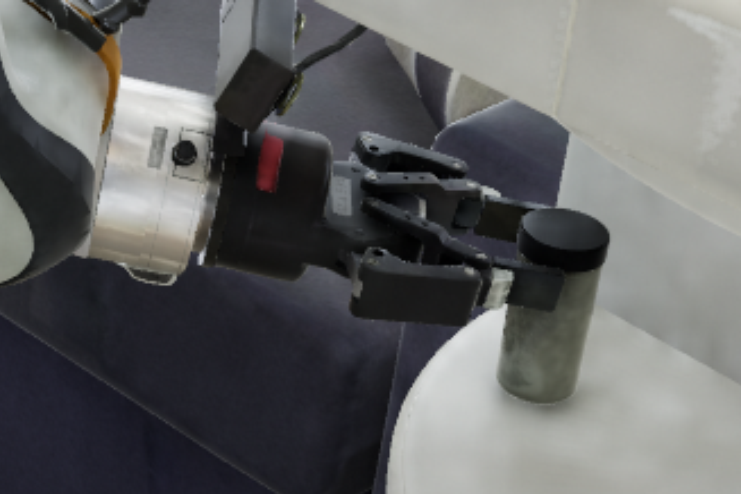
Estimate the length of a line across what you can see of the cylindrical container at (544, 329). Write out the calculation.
Actual size ≈ 4.2 cm
Edges: (505, 321), (586, 338)
Apparent size = √((586 - 505)² + (338 - 321)²) = 83 px
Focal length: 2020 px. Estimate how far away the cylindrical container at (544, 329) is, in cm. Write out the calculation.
Depth = focal length × actual size / apparent size = 2020 × 4.2 / 83 = 102.2 cm
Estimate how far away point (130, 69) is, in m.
1.71
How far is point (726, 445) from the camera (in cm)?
102.5
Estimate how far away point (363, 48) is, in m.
1.82
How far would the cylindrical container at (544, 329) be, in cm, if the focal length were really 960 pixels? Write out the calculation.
Depth = focal length × actual size / apparent size = 960 × 4.2 / 83 = 48.6 cm
